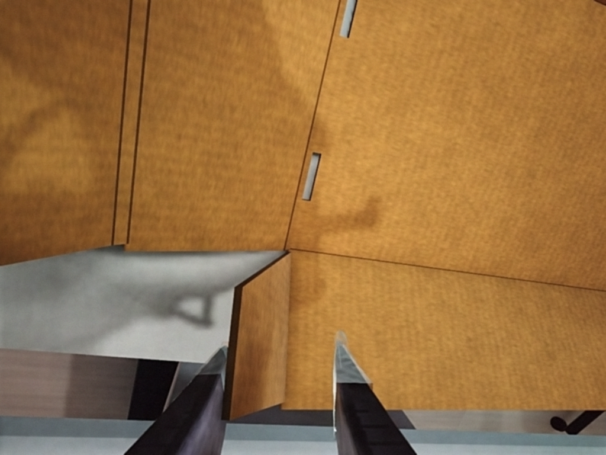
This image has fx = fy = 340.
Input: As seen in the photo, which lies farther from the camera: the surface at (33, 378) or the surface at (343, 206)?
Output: surface at (33, 378)
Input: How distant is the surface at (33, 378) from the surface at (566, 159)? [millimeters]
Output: 1259
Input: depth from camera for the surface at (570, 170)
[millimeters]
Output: 211
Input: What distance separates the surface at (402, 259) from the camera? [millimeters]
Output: 205
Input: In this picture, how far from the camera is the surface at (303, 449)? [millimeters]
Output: 263
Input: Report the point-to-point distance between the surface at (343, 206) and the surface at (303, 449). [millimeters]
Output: 198
